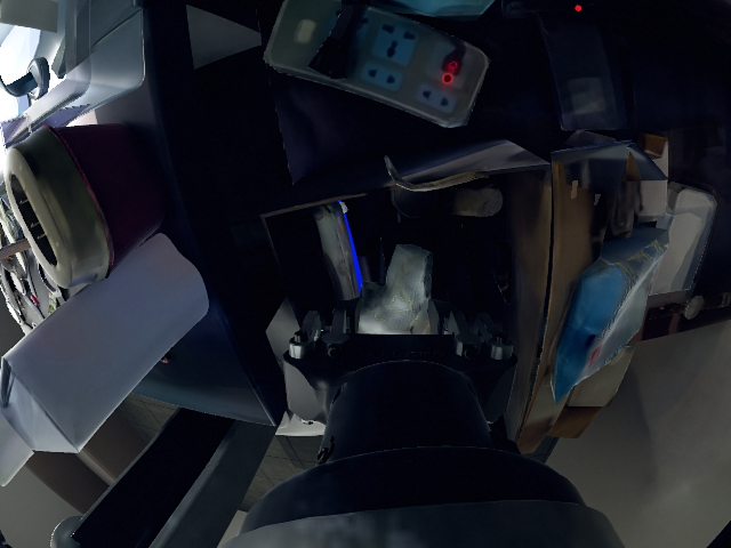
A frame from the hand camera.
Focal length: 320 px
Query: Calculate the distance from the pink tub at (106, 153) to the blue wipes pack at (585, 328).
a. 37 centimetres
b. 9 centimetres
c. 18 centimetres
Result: a
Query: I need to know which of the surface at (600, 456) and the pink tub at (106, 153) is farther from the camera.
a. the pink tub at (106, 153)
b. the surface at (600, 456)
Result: b
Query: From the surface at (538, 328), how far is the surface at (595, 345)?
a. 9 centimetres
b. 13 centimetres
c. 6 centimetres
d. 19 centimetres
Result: c
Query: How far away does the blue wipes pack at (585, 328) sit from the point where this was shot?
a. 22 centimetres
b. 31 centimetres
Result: a
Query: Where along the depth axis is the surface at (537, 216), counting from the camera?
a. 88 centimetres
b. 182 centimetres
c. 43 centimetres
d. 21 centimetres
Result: d
